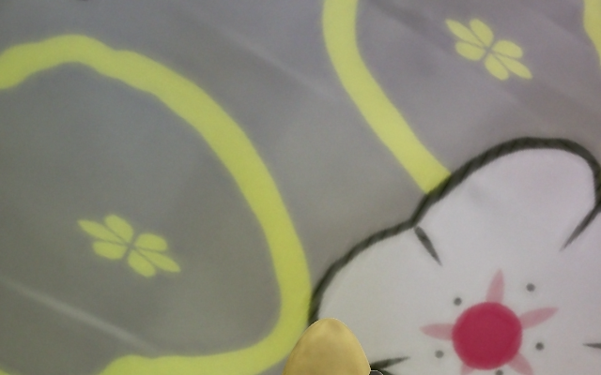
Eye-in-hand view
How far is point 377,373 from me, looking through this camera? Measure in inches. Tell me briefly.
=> The picture puts point 377,373 at a depth of 3.9 inches.
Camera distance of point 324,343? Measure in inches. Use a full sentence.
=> From the viewpoint of this photo, point 324,343 is 3.9 inches away.
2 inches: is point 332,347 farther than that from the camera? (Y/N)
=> Y
